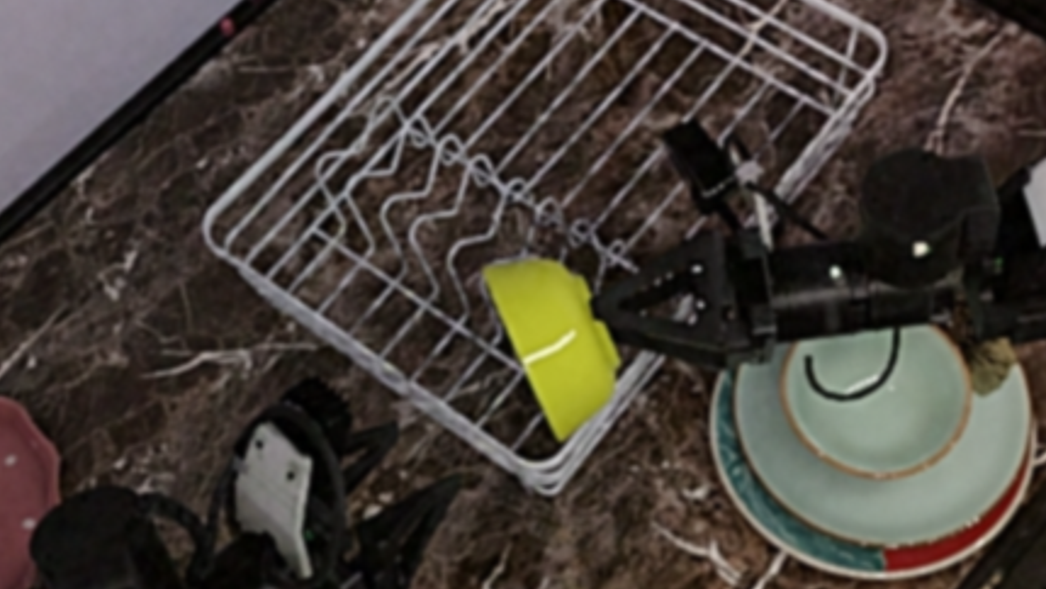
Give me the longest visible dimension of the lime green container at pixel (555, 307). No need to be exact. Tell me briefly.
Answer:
The longest measurement of the lime green container at pixel (555, 307) is around 10 cm.
